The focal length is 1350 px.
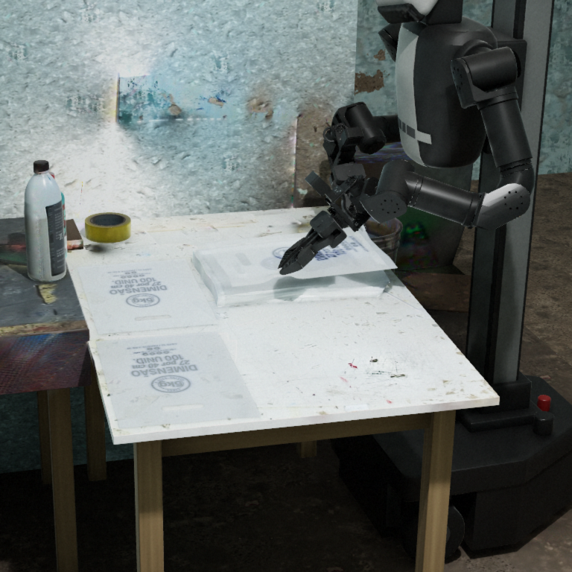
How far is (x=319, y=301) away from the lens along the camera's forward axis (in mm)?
3196

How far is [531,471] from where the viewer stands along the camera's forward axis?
3.490 meters

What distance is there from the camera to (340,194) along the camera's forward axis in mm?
3070

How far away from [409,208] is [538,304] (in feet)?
2.033

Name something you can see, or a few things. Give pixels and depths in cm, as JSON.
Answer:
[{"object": "yellow tape roll", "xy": [103, 223], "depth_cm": 360.3}, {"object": "white printed bag", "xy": [157, 370], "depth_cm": 283.6}]

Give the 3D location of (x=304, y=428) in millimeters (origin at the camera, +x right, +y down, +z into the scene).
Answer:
(39, 291, 2764)

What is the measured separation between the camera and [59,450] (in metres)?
3.262

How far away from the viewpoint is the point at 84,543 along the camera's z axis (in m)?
3.569

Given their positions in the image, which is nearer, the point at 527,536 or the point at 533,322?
the point at 527,536

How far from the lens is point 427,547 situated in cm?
294.1

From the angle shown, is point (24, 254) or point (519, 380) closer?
point (24, 254)

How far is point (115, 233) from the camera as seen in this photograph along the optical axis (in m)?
3.514

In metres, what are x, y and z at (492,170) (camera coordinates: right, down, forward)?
(0.523, -0.293, 3.426)

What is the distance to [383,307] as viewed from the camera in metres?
3.167

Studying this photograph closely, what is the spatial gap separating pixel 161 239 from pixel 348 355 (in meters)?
0.827

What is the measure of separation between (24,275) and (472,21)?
4.040 ft

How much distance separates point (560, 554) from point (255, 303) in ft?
3.644

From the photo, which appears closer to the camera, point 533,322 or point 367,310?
point 367,310
